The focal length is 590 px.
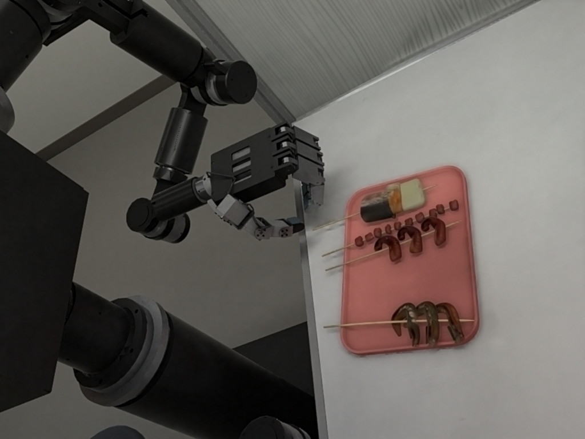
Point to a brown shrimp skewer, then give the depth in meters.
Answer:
(420, 310), 0.860 meters

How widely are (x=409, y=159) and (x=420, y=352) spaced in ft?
1.167

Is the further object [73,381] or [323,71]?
[73,381]

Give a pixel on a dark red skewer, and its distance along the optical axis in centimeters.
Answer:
(440, 239), 89.5 centimeters

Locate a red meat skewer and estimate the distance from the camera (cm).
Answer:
(370, 236), 97.4 cm

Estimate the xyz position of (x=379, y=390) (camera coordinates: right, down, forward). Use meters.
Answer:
(0.125, 0.245, 0.847)

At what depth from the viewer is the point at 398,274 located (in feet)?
3.039

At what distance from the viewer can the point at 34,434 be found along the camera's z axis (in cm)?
237.3

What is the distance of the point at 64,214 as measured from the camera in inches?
29.60

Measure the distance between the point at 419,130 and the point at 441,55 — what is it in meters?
0.177

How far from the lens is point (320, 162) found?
95.1cm

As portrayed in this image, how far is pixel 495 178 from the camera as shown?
0.924 meters

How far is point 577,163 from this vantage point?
33.88 inches

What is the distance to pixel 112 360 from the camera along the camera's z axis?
802mm

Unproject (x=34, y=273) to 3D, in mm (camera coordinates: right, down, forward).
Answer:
(-294, 62, 674)

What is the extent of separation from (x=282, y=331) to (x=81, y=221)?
0.765m

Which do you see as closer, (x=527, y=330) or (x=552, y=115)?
(x=527, y=330)

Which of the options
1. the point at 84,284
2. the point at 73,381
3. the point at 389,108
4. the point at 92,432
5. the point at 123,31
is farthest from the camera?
the point at 84,284

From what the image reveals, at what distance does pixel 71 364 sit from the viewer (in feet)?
2.581

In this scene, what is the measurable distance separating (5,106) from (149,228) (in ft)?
1.154
